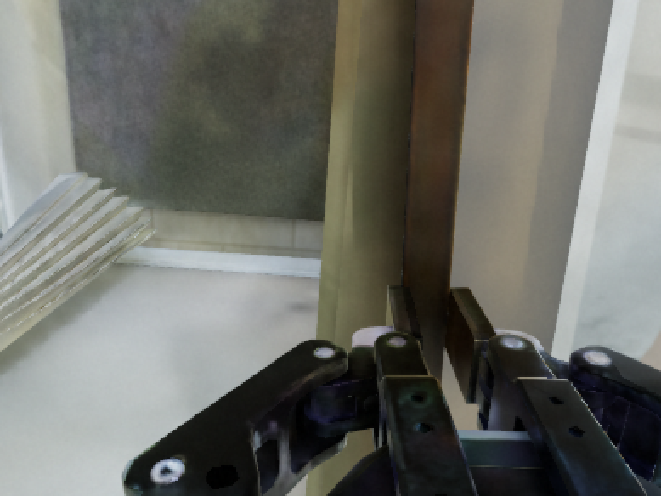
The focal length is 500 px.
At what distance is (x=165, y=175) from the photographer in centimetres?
105.6

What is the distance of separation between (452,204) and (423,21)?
53mm

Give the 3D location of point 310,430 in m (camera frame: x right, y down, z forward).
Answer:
(-0.005, 0.045, 0.123)

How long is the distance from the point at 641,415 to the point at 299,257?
101.2cm

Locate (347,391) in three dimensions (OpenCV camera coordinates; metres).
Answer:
(0.004, 0.034, 0.119)

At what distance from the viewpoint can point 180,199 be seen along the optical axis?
42.20 inches

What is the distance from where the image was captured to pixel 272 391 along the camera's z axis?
0.105m

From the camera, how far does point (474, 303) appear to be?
0.506ft

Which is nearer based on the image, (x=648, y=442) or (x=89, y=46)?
(x=648, y=442)

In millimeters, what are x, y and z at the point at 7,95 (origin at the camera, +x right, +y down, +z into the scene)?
(-550, -258, 871)

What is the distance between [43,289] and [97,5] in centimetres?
56.1

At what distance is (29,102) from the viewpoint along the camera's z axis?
0.919 m

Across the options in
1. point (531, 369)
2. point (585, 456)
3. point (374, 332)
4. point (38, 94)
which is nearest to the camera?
point (585, 456)

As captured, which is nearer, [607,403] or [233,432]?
[233,432]

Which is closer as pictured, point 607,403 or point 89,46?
point 607,403

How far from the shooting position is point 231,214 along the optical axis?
108.9cm

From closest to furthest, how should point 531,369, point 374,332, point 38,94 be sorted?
1. point 531,369
2. point 374,332
3. point 38,94

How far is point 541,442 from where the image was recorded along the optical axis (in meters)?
0.087

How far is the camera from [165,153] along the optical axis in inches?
41.01

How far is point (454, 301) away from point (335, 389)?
0.057 m

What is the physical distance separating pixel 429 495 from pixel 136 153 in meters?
1.078

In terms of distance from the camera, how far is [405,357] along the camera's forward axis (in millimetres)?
118

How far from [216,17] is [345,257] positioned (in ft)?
2.968
